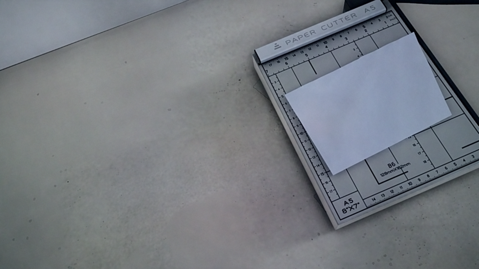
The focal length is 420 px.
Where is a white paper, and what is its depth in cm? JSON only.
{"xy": [366, 110], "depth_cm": 45.1}
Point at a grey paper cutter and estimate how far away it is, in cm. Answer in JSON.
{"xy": [310, 49], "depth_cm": 49.1}
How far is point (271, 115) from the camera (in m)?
0.50
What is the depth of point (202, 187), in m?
0.48
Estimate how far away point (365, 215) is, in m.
0.42
